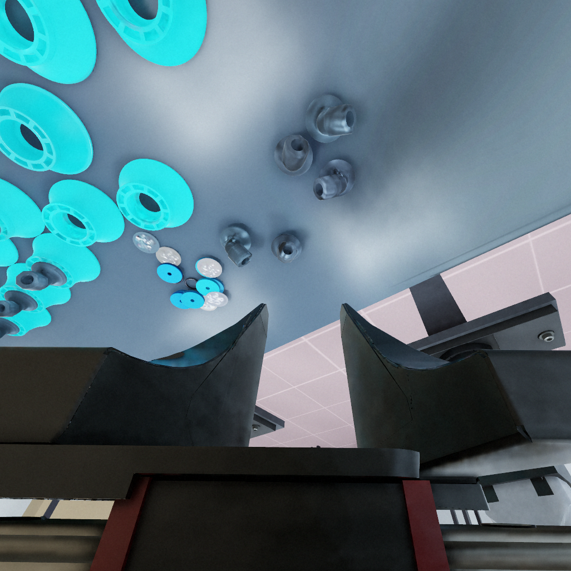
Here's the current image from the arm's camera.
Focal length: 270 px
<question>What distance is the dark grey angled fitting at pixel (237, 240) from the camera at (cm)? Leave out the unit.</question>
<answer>25.5</answer>
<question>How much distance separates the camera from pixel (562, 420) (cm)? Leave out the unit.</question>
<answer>2.7</answer>
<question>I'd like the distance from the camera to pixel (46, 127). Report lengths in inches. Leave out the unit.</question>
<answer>8.0</answer>
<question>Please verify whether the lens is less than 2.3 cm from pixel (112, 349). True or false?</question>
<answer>false</answer>
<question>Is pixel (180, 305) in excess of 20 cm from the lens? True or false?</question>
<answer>true</answer>
